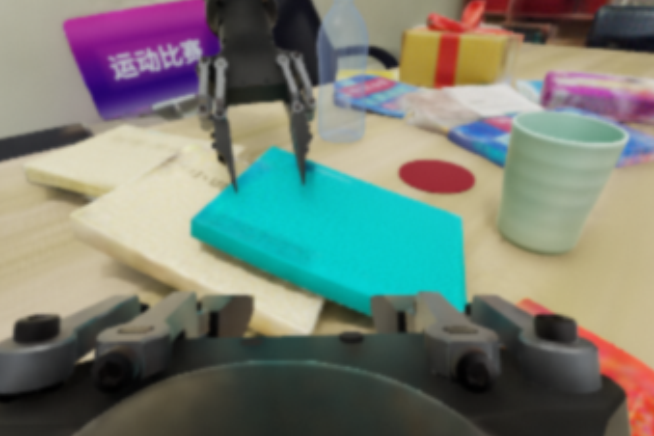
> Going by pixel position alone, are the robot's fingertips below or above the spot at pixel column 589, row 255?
The robot's fingertips appear below the spot at pixel column 589, row 255 in the photo.
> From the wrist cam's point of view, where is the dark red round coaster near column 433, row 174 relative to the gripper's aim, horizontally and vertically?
The move is 144 millimeters to the right and 97 millimeters up.
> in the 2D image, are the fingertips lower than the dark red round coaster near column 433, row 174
Yes.
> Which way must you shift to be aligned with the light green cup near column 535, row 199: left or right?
For the light green cup near column 535, row 199, it's right.
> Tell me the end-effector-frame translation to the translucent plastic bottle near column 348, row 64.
Should be 42 millimeters to the right, 253 millimeters up and 308 millimeters forward.
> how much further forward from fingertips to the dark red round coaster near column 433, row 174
Something like 282 millimeters.
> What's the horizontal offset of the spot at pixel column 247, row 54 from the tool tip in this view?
Something like 59 millimeters to the left.
